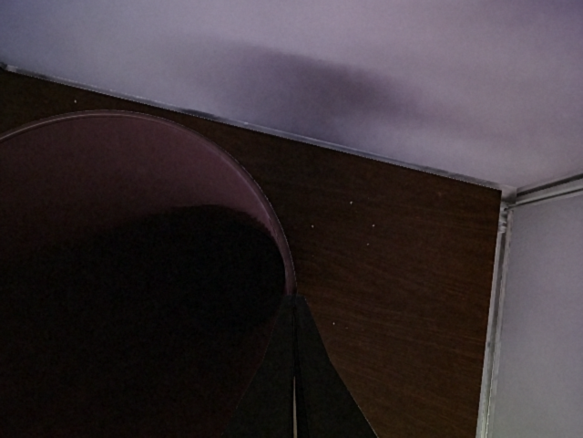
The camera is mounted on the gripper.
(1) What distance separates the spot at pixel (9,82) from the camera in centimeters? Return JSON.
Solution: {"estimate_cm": 47.5}
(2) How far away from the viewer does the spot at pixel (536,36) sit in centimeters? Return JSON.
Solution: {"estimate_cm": 18.9}
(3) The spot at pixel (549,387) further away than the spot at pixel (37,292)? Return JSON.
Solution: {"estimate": true}
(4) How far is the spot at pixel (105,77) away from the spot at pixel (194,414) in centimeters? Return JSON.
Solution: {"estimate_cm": 61.8}
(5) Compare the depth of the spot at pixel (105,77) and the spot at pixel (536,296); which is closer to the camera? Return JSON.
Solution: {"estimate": "spot at pixel (536,296)"}
